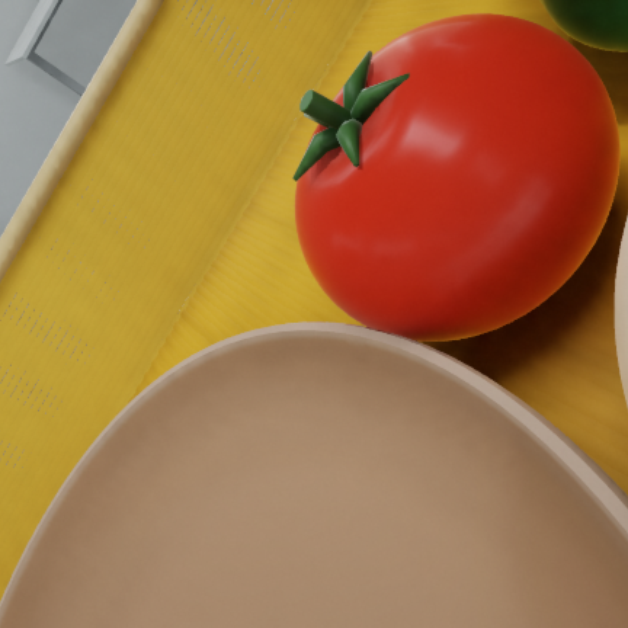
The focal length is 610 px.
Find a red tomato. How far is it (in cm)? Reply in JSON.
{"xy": [447, 170], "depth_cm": 9.1}
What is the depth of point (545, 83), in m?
0.091
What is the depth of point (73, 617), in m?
0.182
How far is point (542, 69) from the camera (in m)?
0.092
